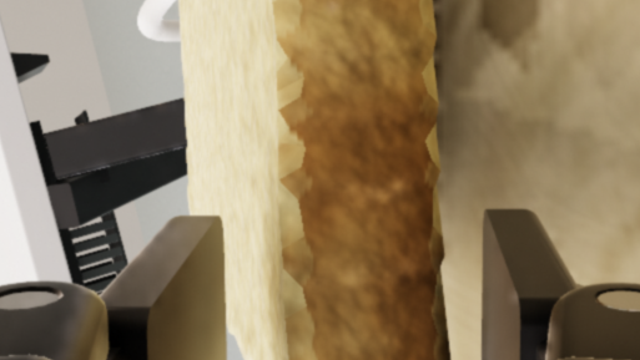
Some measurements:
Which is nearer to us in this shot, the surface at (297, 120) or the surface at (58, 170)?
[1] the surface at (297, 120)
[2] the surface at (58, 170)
[1]
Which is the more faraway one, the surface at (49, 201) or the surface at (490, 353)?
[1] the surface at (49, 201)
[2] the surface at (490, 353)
[1]
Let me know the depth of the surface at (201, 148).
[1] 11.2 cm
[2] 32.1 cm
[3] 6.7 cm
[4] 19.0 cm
[4]
